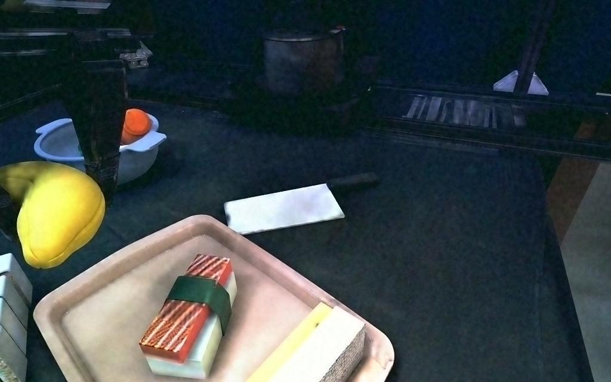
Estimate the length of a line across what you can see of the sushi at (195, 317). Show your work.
Real size ≈ 4.5 cm
Edge pixels: (163, 305), (226, 329)
Apparent size = √((226 − 163)² + (329 − 305)²) = 67 px
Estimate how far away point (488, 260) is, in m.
0.312
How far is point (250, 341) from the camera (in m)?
0.250
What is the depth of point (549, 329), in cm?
25.8
